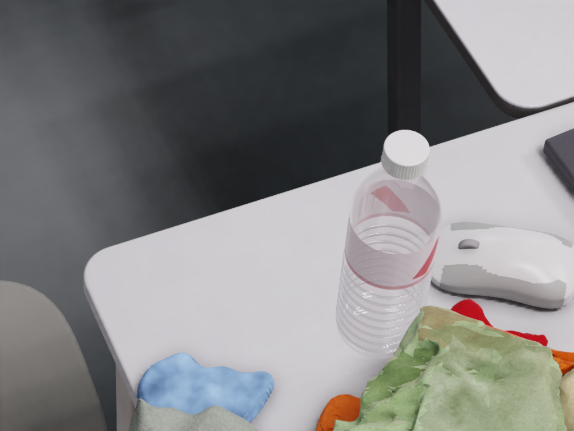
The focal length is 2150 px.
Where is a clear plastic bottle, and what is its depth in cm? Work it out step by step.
Pixel: (371, 257)
Endpoints: (346, 236), (436, 251)
Size in pixels = √((436 - 346)² + (251 - 236)²) = 91 px
True size ≈ 6.3 cm
Distance = focal length × true size / size in pixels = 2150 × 6.3 / 91 = 148.8 cm
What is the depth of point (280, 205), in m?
1.665
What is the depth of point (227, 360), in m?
1.578
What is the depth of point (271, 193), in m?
2.607
